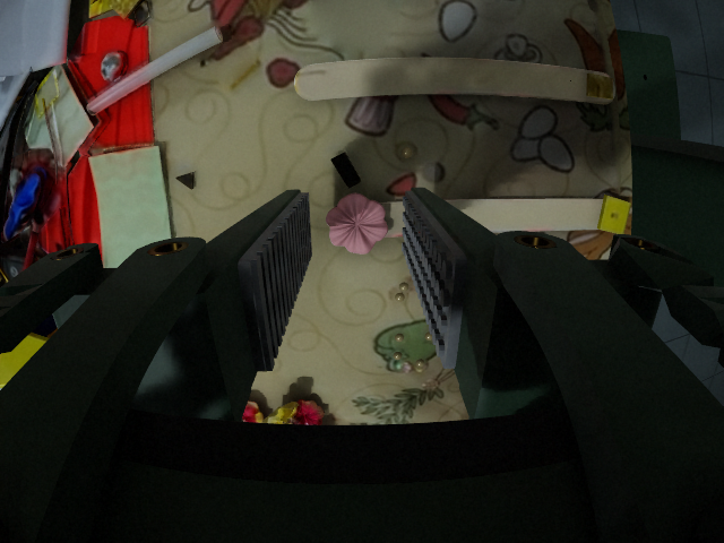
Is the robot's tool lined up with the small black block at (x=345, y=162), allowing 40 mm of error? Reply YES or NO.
YES.
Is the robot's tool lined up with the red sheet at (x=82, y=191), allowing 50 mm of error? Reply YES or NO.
NO.
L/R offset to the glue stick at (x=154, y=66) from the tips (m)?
Best guess: 0.081 m to the left.
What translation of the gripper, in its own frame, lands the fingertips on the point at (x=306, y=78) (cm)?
In the end effector's own frame, reaching the point at (x=306, y=78) takes a move of 1.9 cm to the left, 5.1 cm up and 2.6 cm forward.
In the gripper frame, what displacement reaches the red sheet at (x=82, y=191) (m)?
You'd move 0.128 m to the left, 0.014 m up and 0.023 m forward.
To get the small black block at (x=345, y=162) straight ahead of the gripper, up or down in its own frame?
Shift up.
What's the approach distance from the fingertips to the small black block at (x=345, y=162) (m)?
Estimated 0.026 m.
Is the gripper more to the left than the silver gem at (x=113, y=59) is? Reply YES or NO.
NO.
